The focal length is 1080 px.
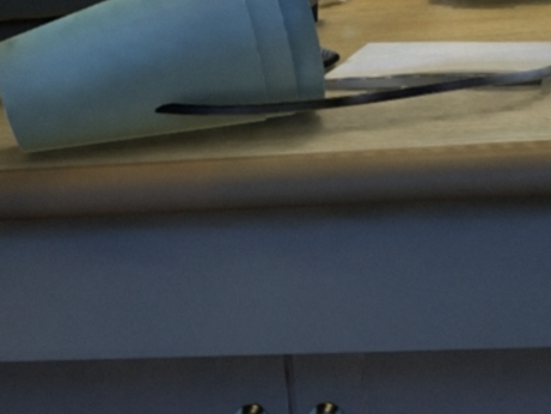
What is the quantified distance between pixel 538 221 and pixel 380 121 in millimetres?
97

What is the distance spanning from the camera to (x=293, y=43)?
540mm

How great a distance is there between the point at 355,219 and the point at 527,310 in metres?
0.10

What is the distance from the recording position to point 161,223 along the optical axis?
55.5cm

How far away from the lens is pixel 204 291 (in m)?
0.56

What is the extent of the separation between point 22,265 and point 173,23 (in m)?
0.15

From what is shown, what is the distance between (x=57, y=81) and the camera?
0.54 meters

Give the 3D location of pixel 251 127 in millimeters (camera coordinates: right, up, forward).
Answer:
(-13, 42, 577)

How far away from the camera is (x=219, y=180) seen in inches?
19.98

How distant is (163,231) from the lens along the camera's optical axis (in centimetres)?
55.7

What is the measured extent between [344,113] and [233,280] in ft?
0.36

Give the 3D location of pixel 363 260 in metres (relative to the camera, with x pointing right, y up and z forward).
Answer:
(0.045, -0.027, 0.545)

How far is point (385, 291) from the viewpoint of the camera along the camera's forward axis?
0.55 meters

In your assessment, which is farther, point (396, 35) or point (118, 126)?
point (396, 35)

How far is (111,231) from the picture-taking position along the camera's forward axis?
1.842 feet

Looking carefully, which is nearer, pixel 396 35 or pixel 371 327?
pixel 371 327

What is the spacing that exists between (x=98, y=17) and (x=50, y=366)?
1.281 ft

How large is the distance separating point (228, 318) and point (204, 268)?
30 mm

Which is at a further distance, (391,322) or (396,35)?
(396,35)

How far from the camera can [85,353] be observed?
58.6cm

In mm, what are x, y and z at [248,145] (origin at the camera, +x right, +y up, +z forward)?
(-14, 31, 540)
